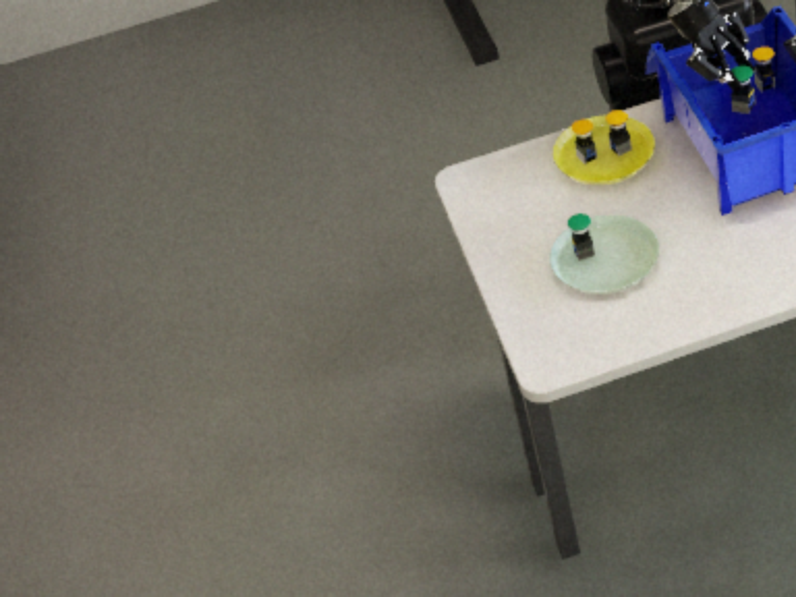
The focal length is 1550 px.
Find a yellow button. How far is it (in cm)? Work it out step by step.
Location: (620, 146)
Edges: (615, 110), (621, 155)
Size in the image = √((621 - 615)² + (155 - 110)²) = 45 px
Actual size ≈ 8.7 cm
Distance from the camera = focal length · actual size / size in the image = 1550 · 8.7 / 45 = 299.7 cm
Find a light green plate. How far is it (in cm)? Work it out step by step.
Location: (620, 258)
Edges: (549, 254), (658, 254)
Size in the image = 658 - 549 = 109 px
Actual size ≈ 18.8 cm
Distance from the camera = focal length · actual size / size in the image = 1550 · 18.8 / 109 = 267.3 cm
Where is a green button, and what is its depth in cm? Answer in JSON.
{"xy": [583, 235], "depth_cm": 263.5}
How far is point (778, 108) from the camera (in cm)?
285.7
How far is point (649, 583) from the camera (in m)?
3.06
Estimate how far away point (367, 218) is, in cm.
396.0
